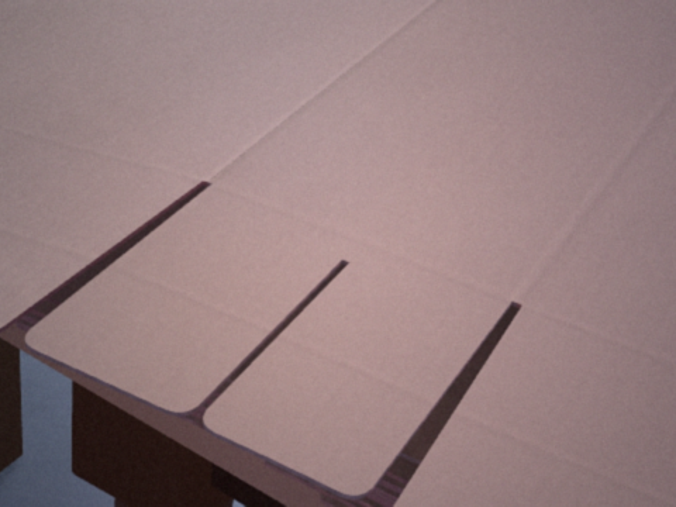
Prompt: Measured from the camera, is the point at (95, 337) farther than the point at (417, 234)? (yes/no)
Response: no

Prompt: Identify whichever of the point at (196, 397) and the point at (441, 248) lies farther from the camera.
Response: the point at (441, 248)

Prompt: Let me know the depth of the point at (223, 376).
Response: 12.3 inches

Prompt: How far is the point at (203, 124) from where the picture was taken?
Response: 16.2 inches

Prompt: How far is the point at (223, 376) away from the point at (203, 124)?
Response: 4.8 inches

